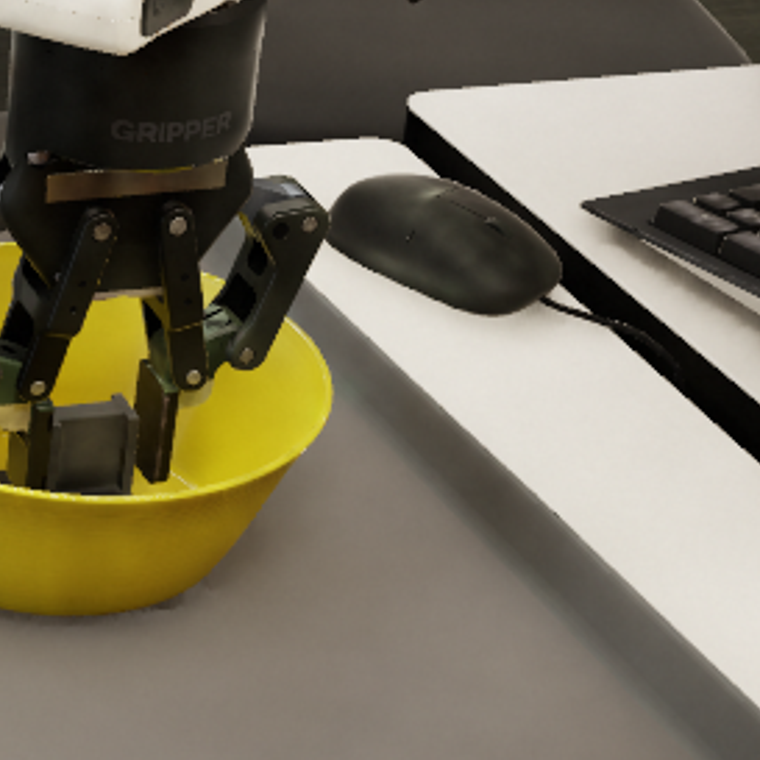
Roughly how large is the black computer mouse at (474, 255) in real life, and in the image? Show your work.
Actual size ≈ 10.0 cm
Opposite edges: (342, 190), (548, 292)
Size in the image = √((548 - 342)² + (292 - 190)²) = 230 px
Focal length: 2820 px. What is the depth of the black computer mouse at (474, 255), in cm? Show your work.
Distance = focal length · actual size / size in the image = 2820 · 10.0 / 230 = 122.6 cm
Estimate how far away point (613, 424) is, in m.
1.077
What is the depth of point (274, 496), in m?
1.003
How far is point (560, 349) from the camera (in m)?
1.128
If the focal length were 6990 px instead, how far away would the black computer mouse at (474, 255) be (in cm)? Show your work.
Distance = focal length · actual size / size in the image = 6990 · 10.0 / 230 = 303.9 cm
